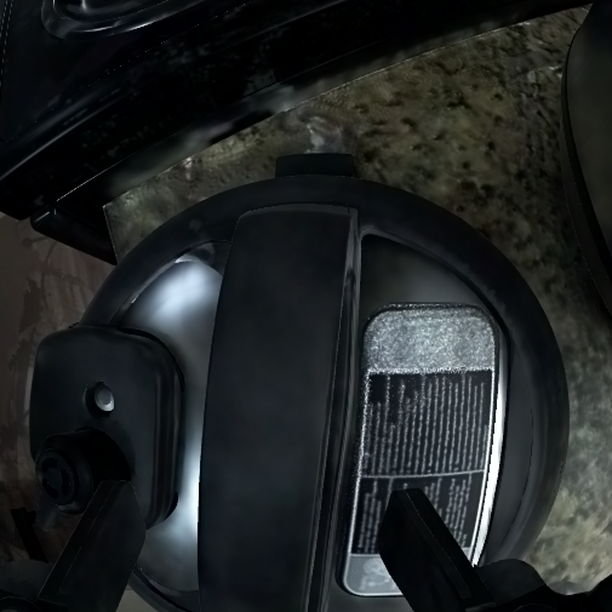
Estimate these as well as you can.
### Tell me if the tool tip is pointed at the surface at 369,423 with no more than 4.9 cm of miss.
yes

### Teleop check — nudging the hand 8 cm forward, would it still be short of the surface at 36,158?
yes

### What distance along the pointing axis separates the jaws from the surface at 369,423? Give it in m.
0.032 m

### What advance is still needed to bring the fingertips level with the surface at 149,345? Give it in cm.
5.2 cm

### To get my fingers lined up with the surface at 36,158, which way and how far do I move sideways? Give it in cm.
left by 11.6 cm

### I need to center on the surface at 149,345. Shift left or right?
left

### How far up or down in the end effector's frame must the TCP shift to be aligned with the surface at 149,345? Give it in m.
up by 0.019 m

